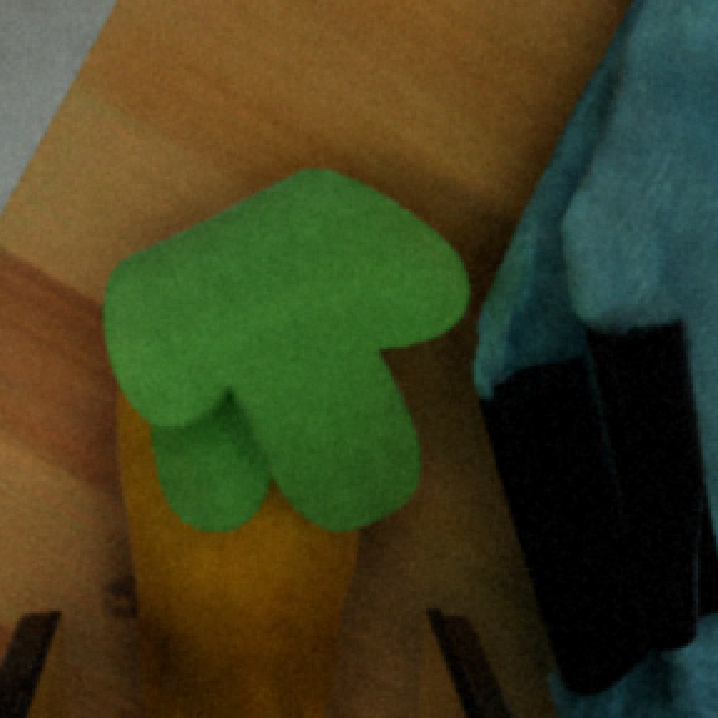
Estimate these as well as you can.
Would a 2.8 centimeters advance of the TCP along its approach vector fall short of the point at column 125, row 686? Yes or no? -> no
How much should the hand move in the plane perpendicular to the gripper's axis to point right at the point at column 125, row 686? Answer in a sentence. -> Centering the claw on the point at column 125, row 686 means moving it 2 centimeters left and 1 centimeter down.
